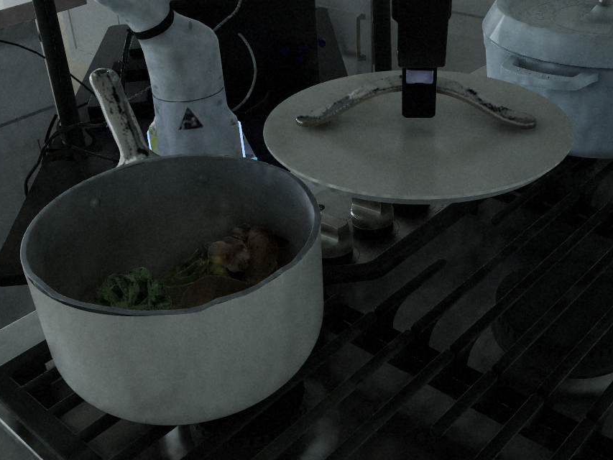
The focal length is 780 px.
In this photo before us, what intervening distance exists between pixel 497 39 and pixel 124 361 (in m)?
0.524

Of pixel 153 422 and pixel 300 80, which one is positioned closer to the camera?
pixel 153 422

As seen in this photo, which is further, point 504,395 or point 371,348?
point 371,348

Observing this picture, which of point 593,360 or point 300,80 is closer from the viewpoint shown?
point 593,360

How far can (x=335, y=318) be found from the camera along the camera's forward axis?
63.2 centimetres

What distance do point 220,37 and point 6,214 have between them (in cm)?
67.2

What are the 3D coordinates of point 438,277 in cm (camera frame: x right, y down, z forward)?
(12.7, 4.6, 75.2)

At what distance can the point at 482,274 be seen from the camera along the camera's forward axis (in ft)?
2.124

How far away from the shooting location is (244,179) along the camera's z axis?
604mm

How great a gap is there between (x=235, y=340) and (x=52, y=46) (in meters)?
1.010

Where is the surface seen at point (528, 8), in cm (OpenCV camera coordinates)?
(24.2, -24.1, 85.3)

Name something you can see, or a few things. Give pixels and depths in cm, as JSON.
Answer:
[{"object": "hob grate", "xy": [496, 410], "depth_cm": 55.0}, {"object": "white pot", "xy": [223, 365], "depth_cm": 47.0}]

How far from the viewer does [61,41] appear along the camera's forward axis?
4.348 feet

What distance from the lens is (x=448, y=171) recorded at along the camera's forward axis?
456 millimetres

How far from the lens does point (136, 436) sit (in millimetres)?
597

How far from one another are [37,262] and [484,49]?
73.43 inches

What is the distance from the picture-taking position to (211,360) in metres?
0.465

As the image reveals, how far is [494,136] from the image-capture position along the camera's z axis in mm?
495
